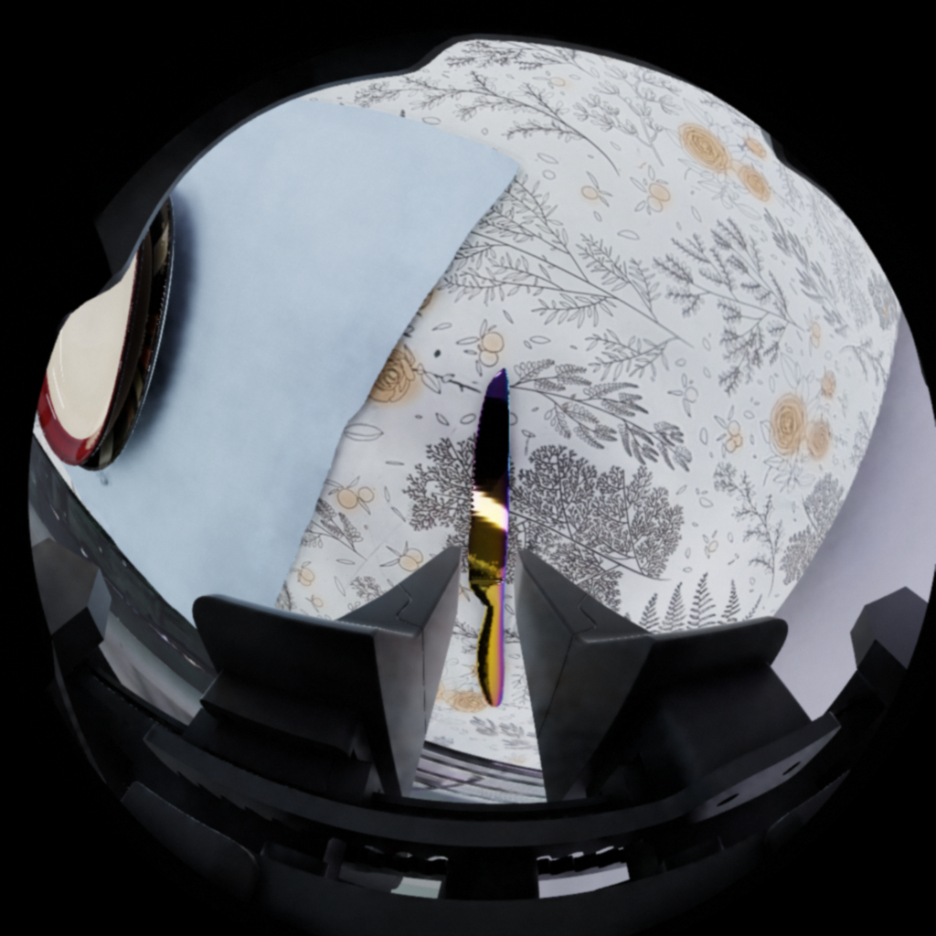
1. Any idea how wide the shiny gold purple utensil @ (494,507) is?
about 0.8 in
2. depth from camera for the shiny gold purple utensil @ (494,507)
about 6.7 in
